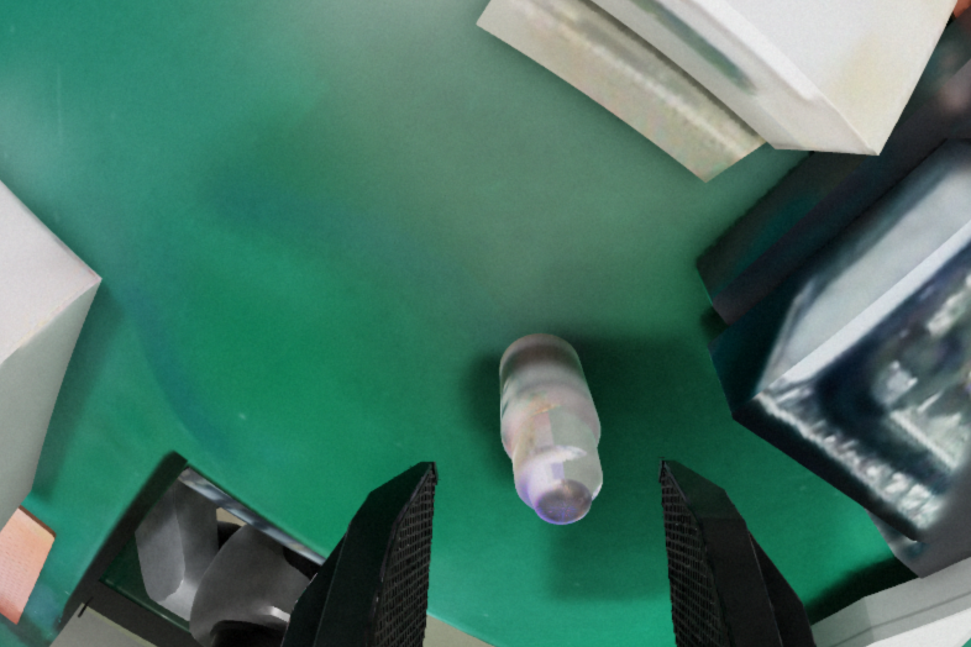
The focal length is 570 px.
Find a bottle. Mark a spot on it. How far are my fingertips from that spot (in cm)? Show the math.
Where the fingertips would meet: pixel (555, 468), depth ≈ 11.3 cm
Bottle: pixel (550, 453), depth ≈ 10.5 cm
Ahead = object depth − fingertip depth = 10.5 − 11.3 = -0.8 cm
Right of the fingertips ≈ -0.1 cm
Down from the fingertips ≈ -0.4 cm
Total distance = √(ahead² + right² + down²) = √((-0.8)² + (-0.1)² + (-0.4)²) = 0.9 cm
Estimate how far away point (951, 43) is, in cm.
8.9
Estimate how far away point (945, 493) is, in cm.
12.6
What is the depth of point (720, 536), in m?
0.078
